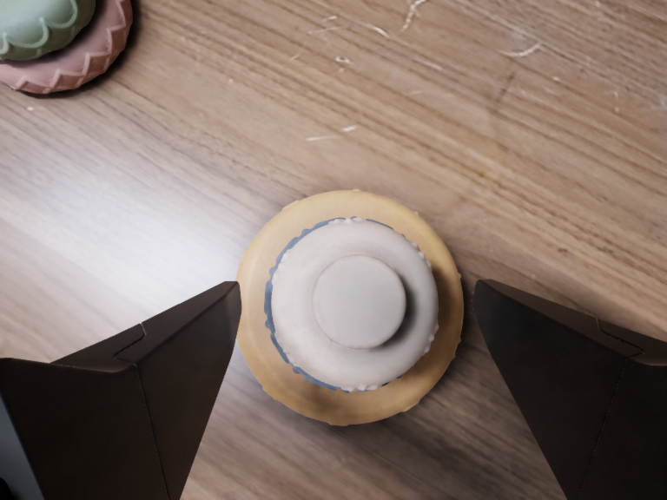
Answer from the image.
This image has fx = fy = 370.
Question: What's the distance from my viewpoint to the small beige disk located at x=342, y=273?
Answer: approximately 10.0 centimeters

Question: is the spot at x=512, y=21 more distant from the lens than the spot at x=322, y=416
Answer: yes

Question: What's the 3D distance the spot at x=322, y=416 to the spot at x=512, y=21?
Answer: approximately 20.4 centimeters

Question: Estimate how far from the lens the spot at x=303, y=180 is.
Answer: approximately 16.9 centimeters

